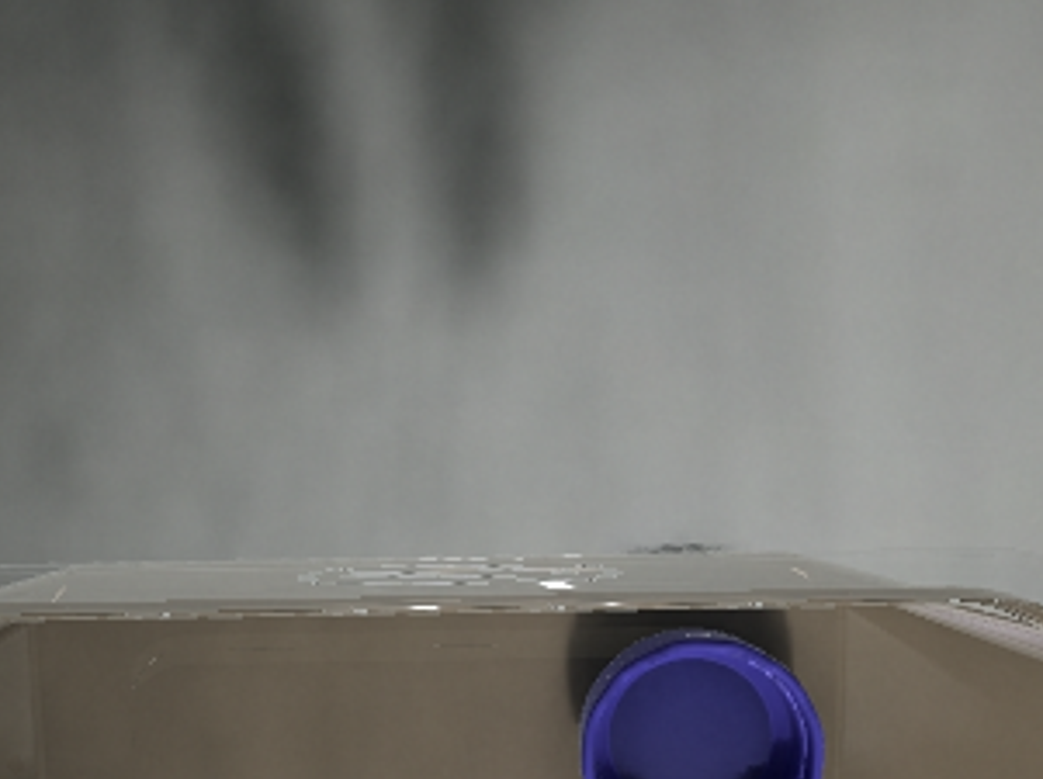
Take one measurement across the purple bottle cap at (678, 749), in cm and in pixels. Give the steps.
Real size ≈ 4.0 cm
Edge pixels: (578, 749), (824, 749)
Size in the image = 824 - 578 = 246 px
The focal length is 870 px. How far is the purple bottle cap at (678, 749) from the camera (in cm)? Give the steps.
Distance = focal length * real size / size in the image = 870 * 4.0 / 246 = 14.1 cm
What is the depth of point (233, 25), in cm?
14.4
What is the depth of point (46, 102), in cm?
14.6
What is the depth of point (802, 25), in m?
0.143
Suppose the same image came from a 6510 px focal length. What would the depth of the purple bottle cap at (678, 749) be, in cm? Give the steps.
Distance = focal length * real size / size in the image = 6510 * 4.0 / 246 = 105.9 cm
